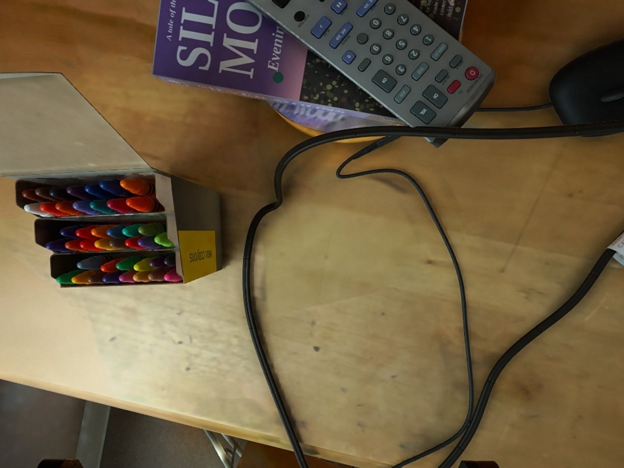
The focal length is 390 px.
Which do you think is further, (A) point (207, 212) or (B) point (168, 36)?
(A) point (207, 212)

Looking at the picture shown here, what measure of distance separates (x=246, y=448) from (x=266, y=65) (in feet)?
1.31

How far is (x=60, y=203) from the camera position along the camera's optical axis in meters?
0.18

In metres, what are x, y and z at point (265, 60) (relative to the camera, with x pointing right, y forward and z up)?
(-0.026, 0.214, 0.097)

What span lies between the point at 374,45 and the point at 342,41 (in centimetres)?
1.7

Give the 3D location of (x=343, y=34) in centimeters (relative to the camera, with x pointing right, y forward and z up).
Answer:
(1.6, 20.1, 10.3)

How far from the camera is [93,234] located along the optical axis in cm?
19.2

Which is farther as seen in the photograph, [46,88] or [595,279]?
[595,279]

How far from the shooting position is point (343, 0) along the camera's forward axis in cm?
20.0

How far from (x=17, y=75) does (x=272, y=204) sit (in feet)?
0.61

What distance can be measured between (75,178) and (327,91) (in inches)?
5.48

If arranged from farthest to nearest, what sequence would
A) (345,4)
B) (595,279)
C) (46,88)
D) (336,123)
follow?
(595,279)
(336,123)
(345,4)
(46,88)

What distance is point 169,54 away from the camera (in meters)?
0.21

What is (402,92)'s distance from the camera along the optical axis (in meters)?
0.20

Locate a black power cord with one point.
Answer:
(562, 129)

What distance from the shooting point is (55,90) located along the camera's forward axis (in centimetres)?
12.2

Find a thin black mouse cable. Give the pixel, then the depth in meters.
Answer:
(384,140), 0.276 meters

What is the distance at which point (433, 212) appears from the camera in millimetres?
280

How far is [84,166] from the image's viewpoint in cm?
17.1
